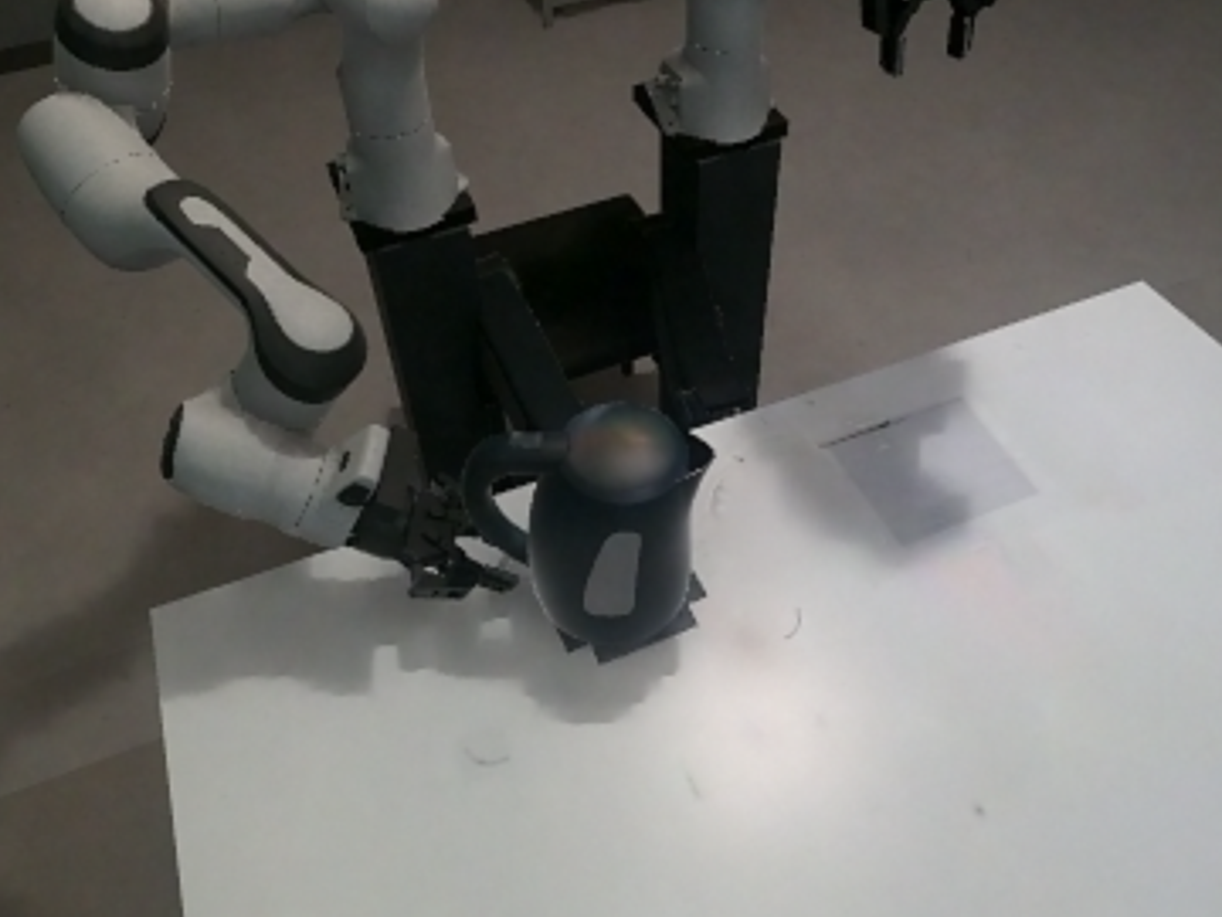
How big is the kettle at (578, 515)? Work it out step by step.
Physical size: about 21.1 cm
Opposite edges: (462, 492), (691, 539)
Size in pixels = sqrt((691 - 462)^2 + (539 - 492)^2) = 234 px
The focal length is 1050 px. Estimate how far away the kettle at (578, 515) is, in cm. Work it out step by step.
Depth = focal length * physical size / size in pixels = 1050 * 21.1 / 234 = 94.7 cm
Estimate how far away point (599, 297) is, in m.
1.810
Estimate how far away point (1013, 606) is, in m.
1.014
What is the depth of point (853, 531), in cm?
108.4
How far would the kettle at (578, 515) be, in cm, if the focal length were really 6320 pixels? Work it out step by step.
Depth = focal length * physical size / size in pixels = 6320 * 21.1 / 234 = 569.9 cm
